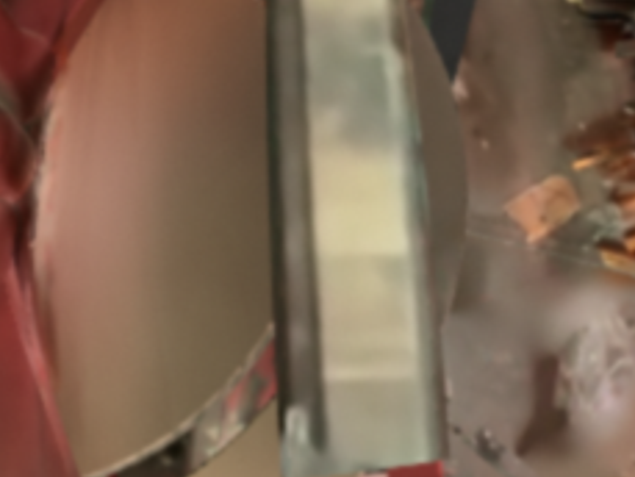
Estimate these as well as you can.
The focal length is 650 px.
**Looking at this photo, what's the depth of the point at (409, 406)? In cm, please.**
12.8 centimeters

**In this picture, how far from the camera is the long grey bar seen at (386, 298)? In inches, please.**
5.3 inches

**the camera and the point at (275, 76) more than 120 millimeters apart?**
Yes

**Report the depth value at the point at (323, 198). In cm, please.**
14.2 centimeters

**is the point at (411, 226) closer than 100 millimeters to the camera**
No

